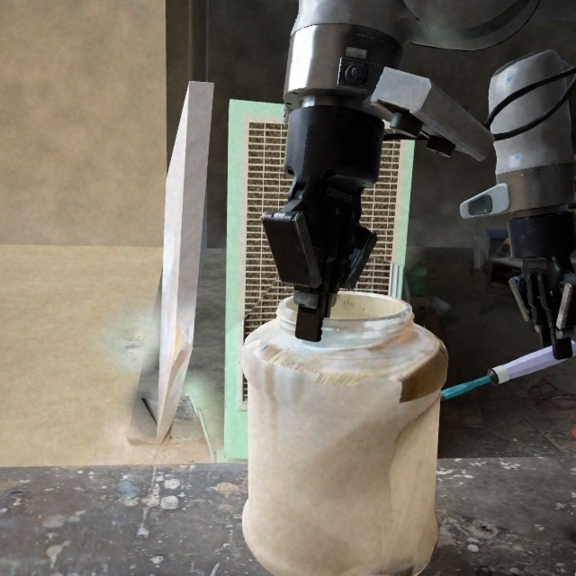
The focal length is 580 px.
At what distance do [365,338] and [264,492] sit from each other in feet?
0.52

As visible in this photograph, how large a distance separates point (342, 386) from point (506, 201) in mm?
378

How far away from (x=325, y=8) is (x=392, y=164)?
1.37m

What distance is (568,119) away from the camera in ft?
2.16

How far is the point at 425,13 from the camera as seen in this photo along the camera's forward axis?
391mm

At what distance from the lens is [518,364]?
27.45 inches

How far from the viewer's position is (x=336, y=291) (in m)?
0.46

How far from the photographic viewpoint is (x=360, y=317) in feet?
1.85

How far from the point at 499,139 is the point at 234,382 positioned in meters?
1.46

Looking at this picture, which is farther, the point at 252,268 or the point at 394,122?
the point at 252,268

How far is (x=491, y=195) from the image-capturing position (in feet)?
2.28

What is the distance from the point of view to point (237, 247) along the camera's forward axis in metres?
1.75

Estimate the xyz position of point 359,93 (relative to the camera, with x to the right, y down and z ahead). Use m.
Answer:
(0.051, -0.138, 0.413)

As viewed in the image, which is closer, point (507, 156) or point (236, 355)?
point (507, 156)

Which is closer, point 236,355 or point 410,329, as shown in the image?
point 410,329

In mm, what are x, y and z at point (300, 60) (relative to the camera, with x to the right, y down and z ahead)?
(9, -166, 425)

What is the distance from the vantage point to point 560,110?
65.0 centimetres
